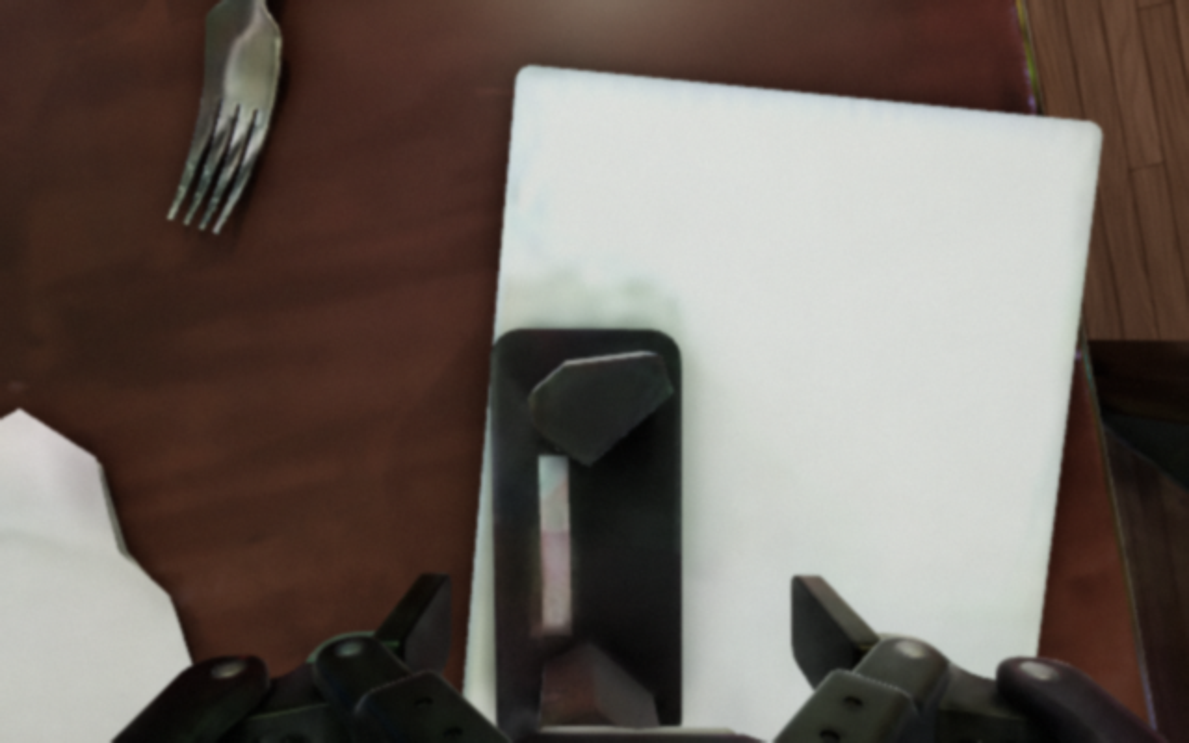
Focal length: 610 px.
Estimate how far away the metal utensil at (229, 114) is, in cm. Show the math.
Actual span ≈ 2.4 cm
Edge pixels: (200, 109), (271, 122)
Apparent span = √((271 - 200)² + (122 - 109)²) = 72 px
Distance = focal length × actual span / apparent span = 610 × 2.4 / 72 = 20.3 cm
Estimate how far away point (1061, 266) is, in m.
0.210
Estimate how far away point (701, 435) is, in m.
0.210
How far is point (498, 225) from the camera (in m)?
0.213
